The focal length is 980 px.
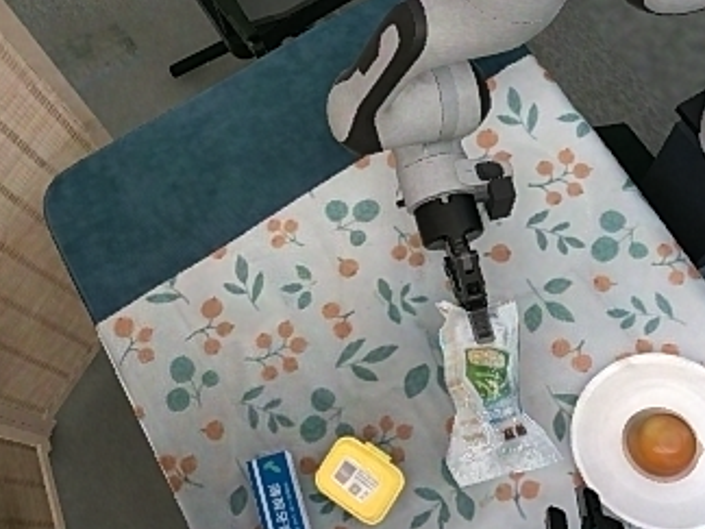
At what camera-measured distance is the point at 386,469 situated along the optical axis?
1.171m

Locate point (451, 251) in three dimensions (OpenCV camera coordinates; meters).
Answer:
(0.111, -0.016, 1.144)

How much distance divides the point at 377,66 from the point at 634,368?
20.05 inches

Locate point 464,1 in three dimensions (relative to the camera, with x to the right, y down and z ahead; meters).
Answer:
(0.100, -0.236, 0.879)

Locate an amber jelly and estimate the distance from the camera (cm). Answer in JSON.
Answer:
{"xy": [656, 445], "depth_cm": 117.0}

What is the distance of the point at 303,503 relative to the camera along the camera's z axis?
121.9cm

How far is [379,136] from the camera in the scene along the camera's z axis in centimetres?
108.4

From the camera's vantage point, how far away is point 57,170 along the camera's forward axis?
150.1 centimetres

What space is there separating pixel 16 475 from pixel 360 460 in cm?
86.0

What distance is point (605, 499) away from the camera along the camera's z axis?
3.902 feet

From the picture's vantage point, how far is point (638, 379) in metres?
1.239

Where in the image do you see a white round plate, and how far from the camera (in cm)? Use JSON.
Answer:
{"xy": [592, 416], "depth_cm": 122.9}

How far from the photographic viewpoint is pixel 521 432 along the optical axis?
1134mm

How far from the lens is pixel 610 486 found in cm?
120.5
